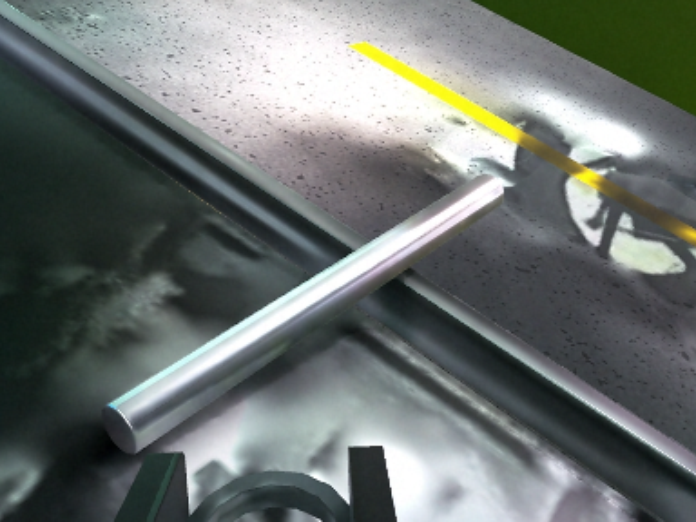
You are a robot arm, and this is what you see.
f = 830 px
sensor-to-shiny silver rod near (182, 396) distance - 22.2 centimeters
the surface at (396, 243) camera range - 28.7 centimeters
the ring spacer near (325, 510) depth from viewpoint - 16.0 centimeters
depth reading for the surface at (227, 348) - 23.5 centimeters
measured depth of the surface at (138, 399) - 21.6 centimeters
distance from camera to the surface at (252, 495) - 16.3 centimeters
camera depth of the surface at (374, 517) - 12.8 centimeters
